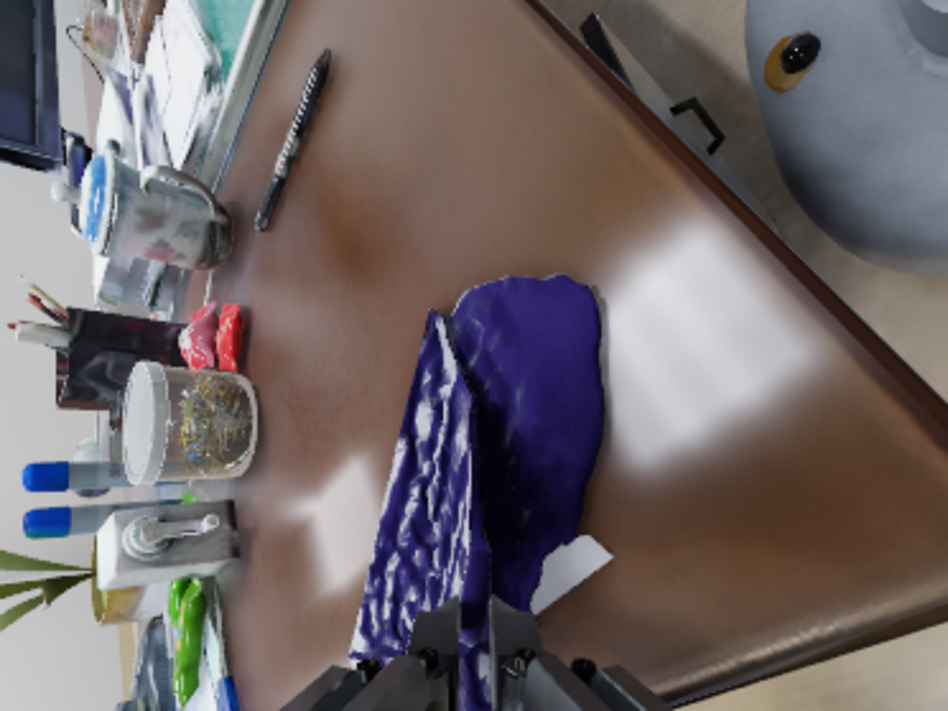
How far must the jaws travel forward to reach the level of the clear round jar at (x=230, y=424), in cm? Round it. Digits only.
22
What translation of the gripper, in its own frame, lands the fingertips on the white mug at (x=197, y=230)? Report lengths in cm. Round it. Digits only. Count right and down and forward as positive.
(-24, -22, 27)
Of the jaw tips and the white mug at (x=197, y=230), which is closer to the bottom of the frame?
the jaw tips
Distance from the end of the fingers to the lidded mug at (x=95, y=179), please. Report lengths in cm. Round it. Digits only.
45
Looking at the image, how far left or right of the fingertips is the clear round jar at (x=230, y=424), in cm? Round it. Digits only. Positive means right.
-19
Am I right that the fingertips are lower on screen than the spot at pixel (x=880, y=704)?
no
